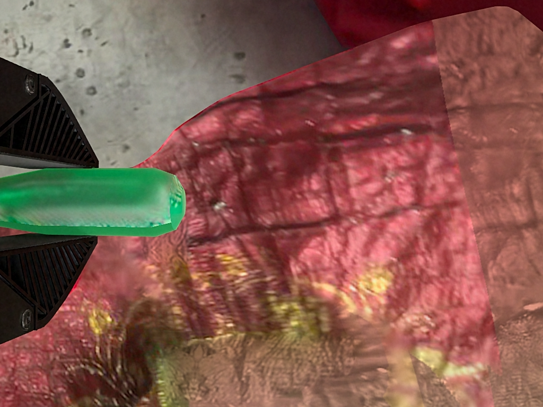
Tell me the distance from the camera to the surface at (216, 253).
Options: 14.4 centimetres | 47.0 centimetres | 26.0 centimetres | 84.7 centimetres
26.0 centimetres

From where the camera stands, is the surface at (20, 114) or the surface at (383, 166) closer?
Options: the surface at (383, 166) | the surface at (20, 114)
the surface at (20, 114)

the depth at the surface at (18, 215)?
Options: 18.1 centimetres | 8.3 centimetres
18.1 centimetres

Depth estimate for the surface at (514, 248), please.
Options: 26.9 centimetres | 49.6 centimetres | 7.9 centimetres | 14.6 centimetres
26.9 centimetres

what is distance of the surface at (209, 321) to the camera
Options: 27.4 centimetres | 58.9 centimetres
27.4 centimetres

